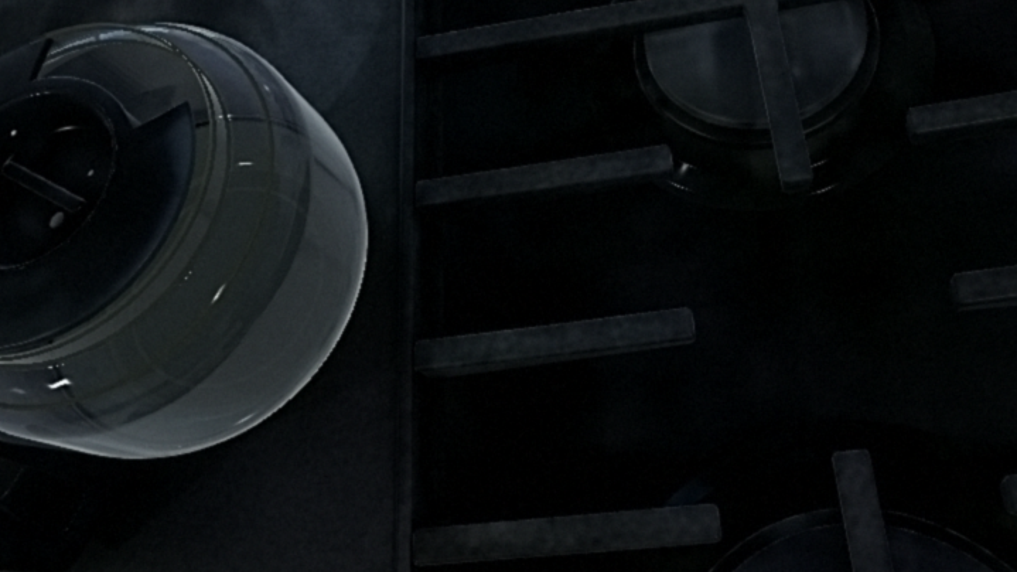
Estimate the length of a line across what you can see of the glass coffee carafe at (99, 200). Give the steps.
True size ≈ 15.2 cm
Edge pixels: (99, 22), (99, 523)
Size in the image = 523 - 22 = 501 px
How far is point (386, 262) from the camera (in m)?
0.307
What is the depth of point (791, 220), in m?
0.333
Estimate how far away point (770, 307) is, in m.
0.322
